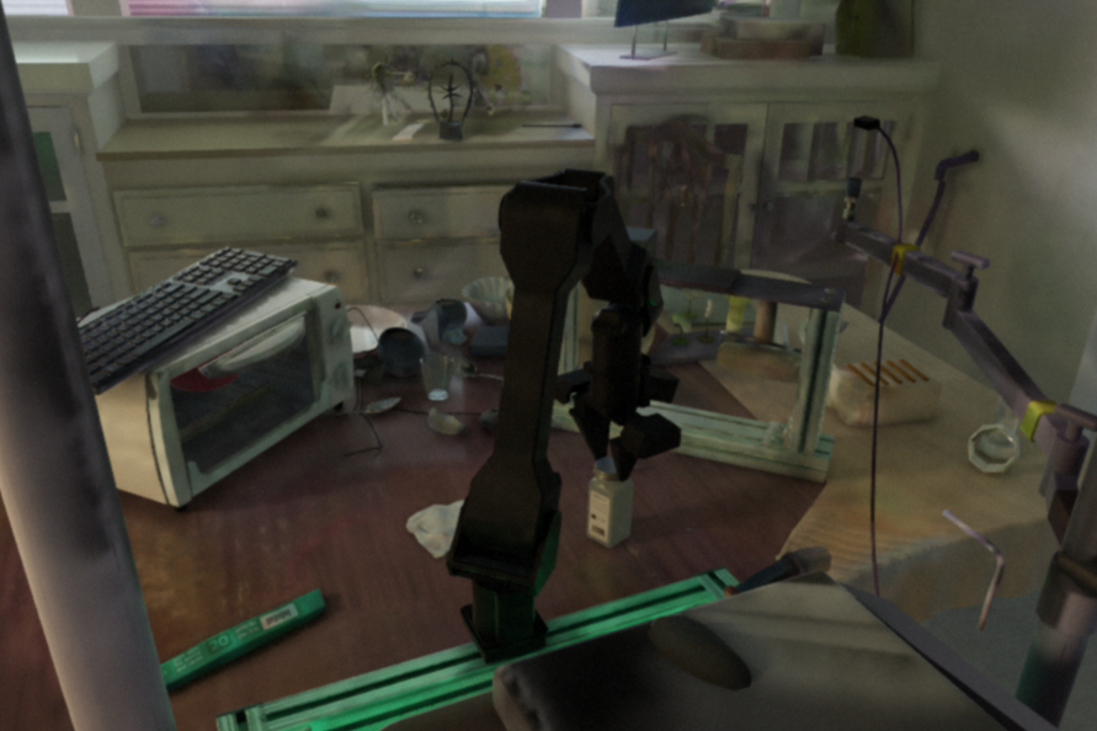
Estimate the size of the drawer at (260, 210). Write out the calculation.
Physical size ≈ 63.9 cm
Edges: (118, 218), (360, 206)
Size in the image = √((360 − 118)² + (218 − 206)²) = 242 px
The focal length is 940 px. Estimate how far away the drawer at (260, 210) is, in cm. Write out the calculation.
Depth = focal length × physical size / size in the image = 940 × 63.9 / 242 = 248.2 cm
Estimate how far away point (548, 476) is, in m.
0.829
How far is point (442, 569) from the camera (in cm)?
114.0
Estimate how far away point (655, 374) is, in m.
1.121
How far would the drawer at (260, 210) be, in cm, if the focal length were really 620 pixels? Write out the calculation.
Depth = focal length × physical size / size in the image = 620 × 63.9 / 242 = 163.7 cm
